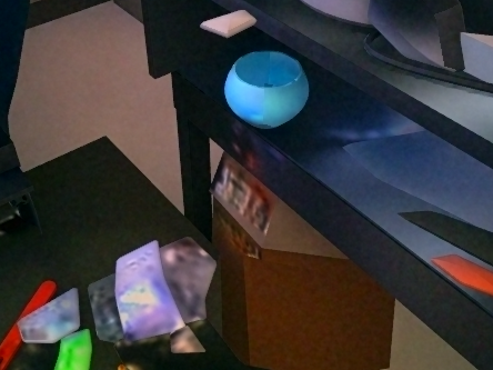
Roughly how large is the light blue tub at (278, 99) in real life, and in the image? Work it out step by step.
Actual span ≈ 10.3 cm
Edge pixels: (229, 106), (302, 69)
Span in pixels = √((302 − 229)² + (106 − 69)²) = 82 px
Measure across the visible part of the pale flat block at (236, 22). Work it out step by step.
Actual span ≈ 4.6 cm
Edge pixels: (209, 31), (254, 17)
Span in pixels = √((254 − 209)² + (31 − 17)²) = 47 px
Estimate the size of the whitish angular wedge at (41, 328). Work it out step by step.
Actual span ≈ 9.0 cm
Edge pixels: (22, 340), (78, 306)
Span in pixels = √((78 − 22)² + (340 − 306)²) = 66 px
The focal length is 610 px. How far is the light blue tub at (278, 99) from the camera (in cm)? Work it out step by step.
Distance = focal length × actual span / span in pixels = 610 × 10.3 / 82 = 76.6 cm
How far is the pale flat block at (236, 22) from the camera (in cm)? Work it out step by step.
Distance = focal length × actual span / span in pixels = 610 × 4.6 / 47 = 59.7 cm
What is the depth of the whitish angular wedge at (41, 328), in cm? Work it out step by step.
Distance = focal length × actual span / span in pixels = 610 × 9.0 / 66 = 83.2 cm
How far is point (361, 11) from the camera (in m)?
0.551
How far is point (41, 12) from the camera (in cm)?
257.2
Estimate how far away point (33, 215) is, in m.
1.004
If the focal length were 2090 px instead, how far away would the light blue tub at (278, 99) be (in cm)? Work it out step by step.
Distance = focal length × actual span / span in pixels = 2090 × 10.3 / 82 = 262.5 cm
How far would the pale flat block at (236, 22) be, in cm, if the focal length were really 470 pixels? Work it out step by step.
Distance = focal length × actual span / span in pixels = 470 × 4.6 / 47 = 46.0 cm
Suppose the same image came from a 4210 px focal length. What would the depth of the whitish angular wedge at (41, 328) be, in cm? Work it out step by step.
Distance = focal length × actual span / span in pixels = 4210 × 9.0 / 66 = 574.1 cm
